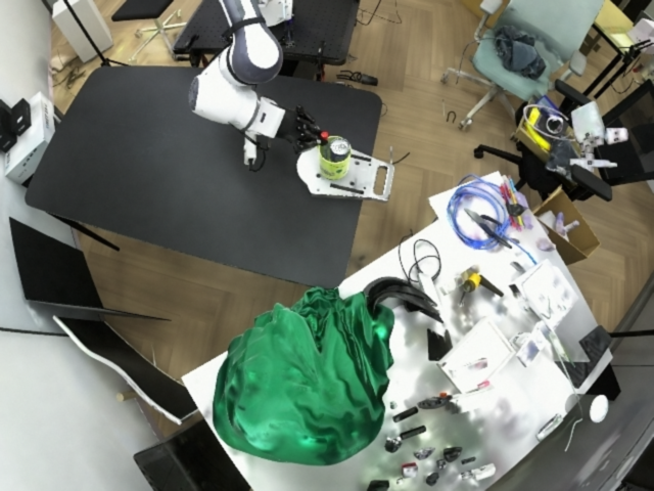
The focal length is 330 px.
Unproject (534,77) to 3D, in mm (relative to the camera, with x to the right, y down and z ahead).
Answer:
(1144, -924, 1429)

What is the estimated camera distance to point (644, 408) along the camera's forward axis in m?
0.857

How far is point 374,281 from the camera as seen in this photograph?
0.913m

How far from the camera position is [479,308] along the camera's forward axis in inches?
35.46

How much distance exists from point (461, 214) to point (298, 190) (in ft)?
1.646

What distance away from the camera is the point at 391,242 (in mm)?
1717

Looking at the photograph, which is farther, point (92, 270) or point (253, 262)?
point (92, 270)

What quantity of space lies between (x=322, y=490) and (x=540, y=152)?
63.43 inches

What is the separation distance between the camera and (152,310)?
1.588 m

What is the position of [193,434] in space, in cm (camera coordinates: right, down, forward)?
(-57.8, 81.6, 121.0)

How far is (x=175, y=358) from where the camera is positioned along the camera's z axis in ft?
5.008

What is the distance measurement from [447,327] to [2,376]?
1.441 metres

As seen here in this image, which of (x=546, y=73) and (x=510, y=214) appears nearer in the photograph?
(x=510, y=214)

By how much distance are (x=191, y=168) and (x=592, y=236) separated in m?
1.722

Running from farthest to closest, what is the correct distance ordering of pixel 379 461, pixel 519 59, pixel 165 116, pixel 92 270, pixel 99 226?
pixel 92 270 > pixel 519 59 > pixel 165 116 > pixel 99 226 > pixel 379 461

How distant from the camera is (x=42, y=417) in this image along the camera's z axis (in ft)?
2.453

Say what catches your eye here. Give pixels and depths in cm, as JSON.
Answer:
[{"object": "green cloth", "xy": [293, 412], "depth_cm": 60.5}]

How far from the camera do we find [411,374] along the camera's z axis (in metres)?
0.849
